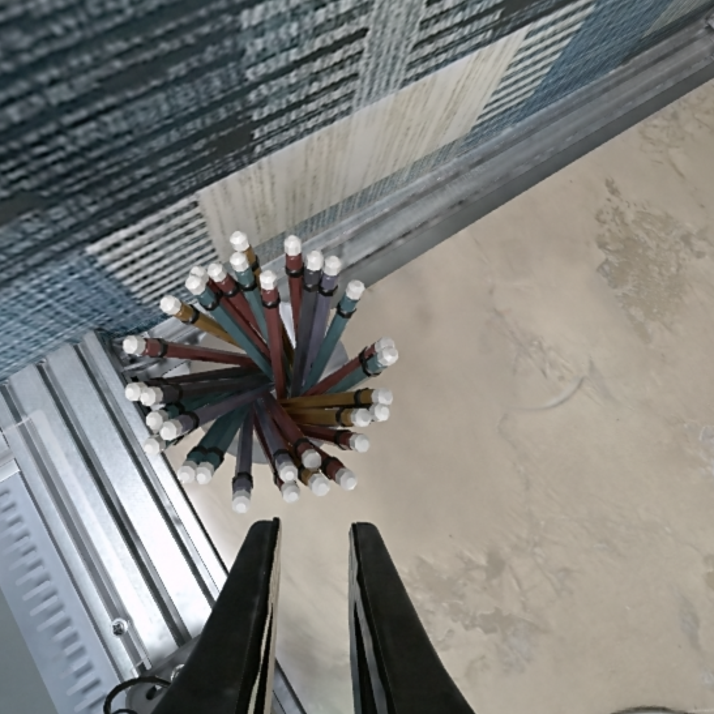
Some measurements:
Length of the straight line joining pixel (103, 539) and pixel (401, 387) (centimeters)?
24.0 centimetres
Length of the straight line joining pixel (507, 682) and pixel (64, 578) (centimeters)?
30.8 centimetres
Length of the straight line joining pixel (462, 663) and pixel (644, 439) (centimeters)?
21.1 centimetres
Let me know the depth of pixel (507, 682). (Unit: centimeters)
32.6 centimetres
